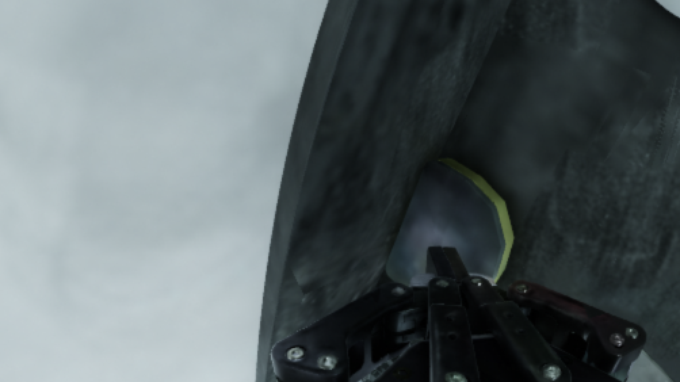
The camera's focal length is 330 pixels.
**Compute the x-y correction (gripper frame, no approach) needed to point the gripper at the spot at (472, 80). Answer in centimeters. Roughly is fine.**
You'd move 2 centimeters right and 10 centimeters up.

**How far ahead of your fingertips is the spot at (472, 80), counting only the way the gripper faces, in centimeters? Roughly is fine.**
Still 3 centimeters.

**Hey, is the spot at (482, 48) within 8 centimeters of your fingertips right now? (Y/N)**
N.

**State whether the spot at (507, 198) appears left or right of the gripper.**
The spot at (507, 198)? right.

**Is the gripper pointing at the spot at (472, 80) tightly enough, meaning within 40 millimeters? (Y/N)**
N.

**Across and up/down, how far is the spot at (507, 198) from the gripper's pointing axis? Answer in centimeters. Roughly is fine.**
Move 4 centimeters right and 3 centimeters up.

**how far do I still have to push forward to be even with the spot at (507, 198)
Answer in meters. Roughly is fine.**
0.02 meters along the approach axis.

